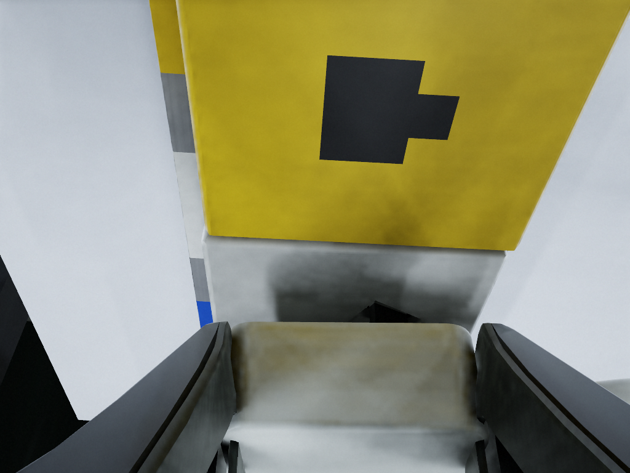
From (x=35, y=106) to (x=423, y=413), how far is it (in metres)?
0.108

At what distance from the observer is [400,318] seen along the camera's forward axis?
0.094 metres

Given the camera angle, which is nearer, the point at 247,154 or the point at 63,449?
the point at 63,449

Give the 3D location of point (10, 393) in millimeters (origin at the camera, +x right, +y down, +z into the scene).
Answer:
(-605, 311, 1170)

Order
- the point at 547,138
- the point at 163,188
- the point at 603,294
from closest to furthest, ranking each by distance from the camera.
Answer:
1. the point at 547,138
2. the point at 163,188
3. the point at 603,294

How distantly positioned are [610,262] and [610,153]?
0.043m

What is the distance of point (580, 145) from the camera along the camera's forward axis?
0.136m

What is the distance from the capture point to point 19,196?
152mm

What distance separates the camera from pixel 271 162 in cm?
7.1

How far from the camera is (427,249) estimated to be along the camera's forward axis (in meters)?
0.084

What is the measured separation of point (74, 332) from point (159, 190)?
0.080 m

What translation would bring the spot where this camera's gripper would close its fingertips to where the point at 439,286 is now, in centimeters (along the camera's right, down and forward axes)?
(1.4, -1.0, 0.8)

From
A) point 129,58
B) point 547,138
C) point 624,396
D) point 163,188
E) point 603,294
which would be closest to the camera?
point 547,138

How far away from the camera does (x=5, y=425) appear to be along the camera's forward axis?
1135 mm

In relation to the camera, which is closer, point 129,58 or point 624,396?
point 624,396

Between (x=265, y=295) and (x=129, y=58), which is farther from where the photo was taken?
(x=129, y=58)

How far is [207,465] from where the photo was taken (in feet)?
0.192

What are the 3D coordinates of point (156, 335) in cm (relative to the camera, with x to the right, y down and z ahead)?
(-5.4, 3.4, 20.1)

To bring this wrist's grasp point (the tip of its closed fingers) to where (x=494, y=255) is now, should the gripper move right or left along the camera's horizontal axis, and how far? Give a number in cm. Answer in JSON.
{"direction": "right", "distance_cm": 2.1}

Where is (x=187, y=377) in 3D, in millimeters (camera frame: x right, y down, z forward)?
(-13, 14, 60)

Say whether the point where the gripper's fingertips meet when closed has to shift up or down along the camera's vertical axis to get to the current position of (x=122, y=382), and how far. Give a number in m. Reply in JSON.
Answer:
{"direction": "down", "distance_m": 0.039}

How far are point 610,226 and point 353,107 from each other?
0.119 meters

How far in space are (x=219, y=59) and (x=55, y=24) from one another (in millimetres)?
73

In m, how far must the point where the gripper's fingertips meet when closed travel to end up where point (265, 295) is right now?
0.019

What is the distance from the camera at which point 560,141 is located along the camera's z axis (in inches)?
2.66

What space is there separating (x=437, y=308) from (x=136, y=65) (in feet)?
0.260

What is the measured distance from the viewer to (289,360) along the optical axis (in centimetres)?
7.7
